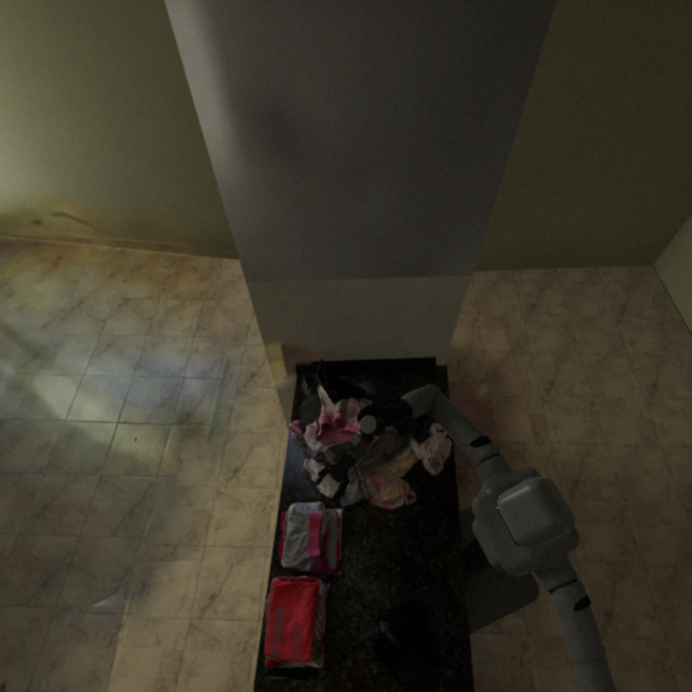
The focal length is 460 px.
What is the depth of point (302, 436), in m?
1.901
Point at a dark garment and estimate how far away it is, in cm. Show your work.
Position in the image: (415, 649)
Edge pixels: (383, 661), (438, 632)
Size in pixels = √((438 − 383)² + (661 − 632)²) = 62 px
Physical size ≈ 19.8 cm
Distance from the camera = focal length × physical size / size in pixels = 460 × 19.8 / 62 = 146.9 cm
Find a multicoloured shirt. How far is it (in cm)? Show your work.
Position in the image: (390, 491)
Edge pixels: (367, 491), (407, 482)
Size in pixels = √((407 − 367)² + (491 − 482)²) = 41 px
Physical size ≈ 16.0 cm
Distance from the camera = focal length × physical size / size in pixels = 460 × 16.0 / 41 = 179.5 cm
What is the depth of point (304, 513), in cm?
165.7
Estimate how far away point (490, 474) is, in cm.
141.3
